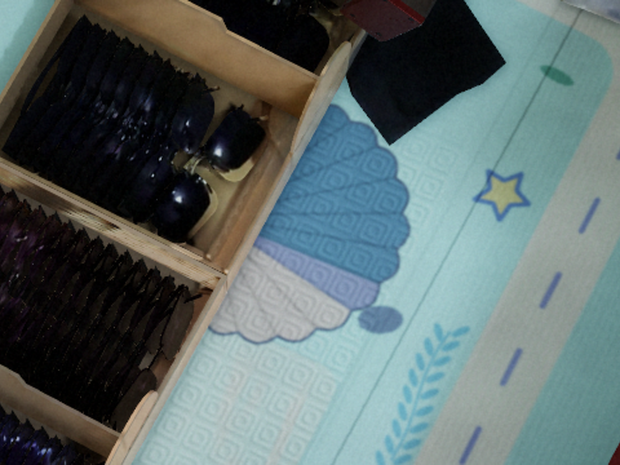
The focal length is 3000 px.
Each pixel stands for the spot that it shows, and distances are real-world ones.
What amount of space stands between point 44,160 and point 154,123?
93mm

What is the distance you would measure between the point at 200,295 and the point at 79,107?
0.595 feet

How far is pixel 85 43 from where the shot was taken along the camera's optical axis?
2.403m

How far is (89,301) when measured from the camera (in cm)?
233.6

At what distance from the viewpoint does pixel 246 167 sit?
2409 millimetres

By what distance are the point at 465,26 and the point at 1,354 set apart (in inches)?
18.43

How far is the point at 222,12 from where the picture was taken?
241.4 cm

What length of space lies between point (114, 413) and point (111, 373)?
0.124 ft

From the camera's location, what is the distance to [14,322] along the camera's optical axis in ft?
7.629

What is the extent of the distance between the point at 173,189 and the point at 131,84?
93 millimetres

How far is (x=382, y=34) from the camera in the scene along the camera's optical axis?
2.303 m

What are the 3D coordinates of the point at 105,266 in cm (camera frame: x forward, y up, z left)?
(234.6, -2.7, 16.0)

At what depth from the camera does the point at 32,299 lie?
2.336 metres

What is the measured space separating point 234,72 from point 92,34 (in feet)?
0.387

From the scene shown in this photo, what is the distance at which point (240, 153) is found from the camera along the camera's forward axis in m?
2.407

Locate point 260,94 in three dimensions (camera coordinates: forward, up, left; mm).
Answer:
(2426, 111, 40)

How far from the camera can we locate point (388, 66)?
2445 millimetres

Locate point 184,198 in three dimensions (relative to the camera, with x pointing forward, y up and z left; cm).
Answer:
(238.7, 2.7, 10.0)
